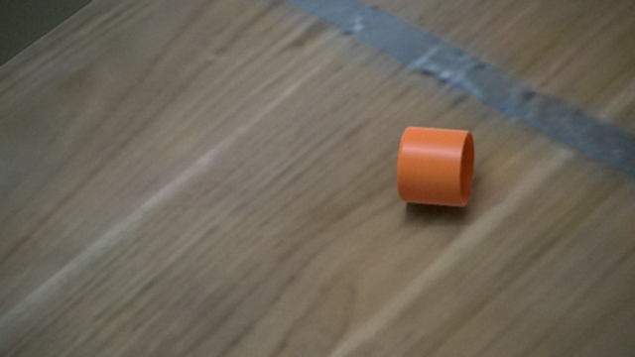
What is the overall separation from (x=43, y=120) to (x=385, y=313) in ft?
0.585

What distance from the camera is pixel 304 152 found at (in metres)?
0.717

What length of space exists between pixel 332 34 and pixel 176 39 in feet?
0.214

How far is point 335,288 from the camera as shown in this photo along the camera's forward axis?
664 millimetres

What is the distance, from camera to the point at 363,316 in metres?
0.653

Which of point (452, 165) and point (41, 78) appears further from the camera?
point (41, 78)

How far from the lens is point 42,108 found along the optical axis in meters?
0.755

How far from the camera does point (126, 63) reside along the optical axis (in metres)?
0.769

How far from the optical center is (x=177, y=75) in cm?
75.9

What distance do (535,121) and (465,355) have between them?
0.385 feet

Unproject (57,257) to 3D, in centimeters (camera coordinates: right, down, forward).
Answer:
(-9.5, 2.9, 69.3)

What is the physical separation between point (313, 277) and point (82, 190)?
104 millimetres

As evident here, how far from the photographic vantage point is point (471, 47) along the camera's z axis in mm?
749

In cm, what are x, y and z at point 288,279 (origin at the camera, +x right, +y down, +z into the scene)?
(-1.0, 3.6, 67.1)

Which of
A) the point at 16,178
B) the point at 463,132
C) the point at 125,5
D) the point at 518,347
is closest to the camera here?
the point at 518,347

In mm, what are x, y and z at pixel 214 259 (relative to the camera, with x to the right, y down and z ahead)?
(-37, 29, 682)

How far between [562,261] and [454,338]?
0.050m

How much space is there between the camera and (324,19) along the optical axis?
0.773 metres

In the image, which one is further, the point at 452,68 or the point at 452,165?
the point at 452,68

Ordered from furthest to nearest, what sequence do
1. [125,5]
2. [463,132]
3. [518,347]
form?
[125,5] → [463,132] → [518,347]

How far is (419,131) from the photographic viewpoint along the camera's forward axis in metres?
0.677

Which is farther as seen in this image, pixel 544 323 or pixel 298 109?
pixel 298 109

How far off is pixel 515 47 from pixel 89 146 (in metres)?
0.171
